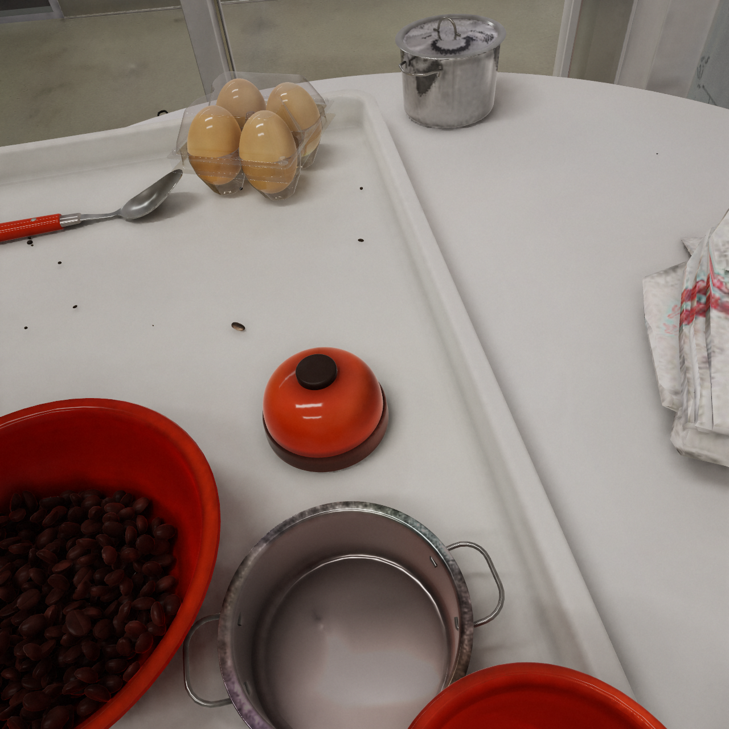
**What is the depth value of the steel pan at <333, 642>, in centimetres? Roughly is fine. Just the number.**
26

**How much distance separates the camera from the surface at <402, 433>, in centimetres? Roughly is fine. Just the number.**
33

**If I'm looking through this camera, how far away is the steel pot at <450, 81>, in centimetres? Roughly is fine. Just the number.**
52

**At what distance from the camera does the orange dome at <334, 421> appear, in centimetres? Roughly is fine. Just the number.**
30

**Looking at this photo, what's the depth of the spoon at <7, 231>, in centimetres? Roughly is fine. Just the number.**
48

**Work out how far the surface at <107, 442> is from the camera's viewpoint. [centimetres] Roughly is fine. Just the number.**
30

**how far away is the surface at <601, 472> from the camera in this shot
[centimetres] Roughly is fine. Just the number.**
31

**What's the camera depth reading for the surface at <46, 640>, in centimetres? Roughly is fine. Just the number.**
26

